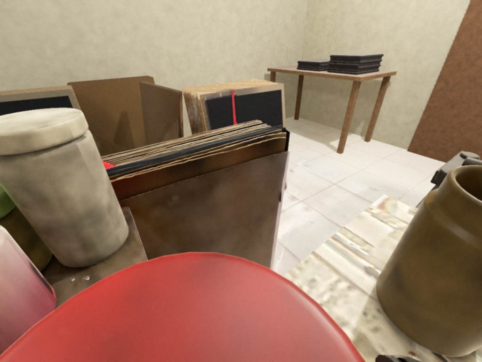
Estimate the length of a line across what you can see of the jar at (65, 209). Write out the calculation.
Actual span ≈ 21.1 cm
Endpoints: (26, 110), (87, 265)
Span in pixels = √((87 − 26)² + (265 − 110)²) = 167 px
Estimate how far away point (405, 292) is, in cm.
18.9
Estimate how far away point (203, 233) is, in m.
0.608
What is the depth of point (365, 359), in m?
0.187
